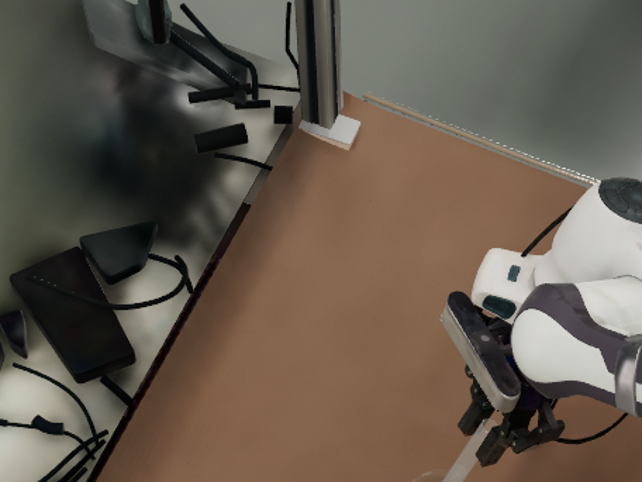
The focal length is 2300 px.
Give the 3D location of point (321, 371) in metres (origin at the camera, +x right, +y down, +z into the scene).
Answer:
(0.001, 0.146, 2.577)

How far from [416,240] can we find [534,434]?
50.6 centimetres

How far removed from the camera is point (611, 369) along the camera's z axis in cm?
191.7

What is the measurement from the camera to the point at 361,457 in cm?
251.9

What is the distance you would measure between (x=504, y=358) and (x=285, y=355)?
0.509 m

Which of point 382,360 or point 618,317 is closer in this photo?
point 618,317

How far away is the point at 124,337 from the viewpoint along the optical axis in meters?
2.575

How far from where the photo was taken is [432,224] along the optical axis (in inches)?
105.22

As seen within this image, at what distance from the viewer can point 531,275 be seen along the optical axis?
2.134 metres

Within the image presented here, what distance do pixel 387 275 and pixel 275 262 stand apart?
0.429 feet

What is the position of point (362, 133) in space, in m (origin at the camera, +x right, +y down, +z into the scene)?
(0.049, -0.128, 2.742)

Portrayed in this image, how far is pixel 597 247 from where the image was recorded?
2.040 meters

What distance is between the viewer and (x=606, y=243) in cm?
203.4

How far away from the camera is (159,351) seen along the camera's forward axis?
259.6cm

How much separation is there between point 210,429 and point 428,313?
283 mm
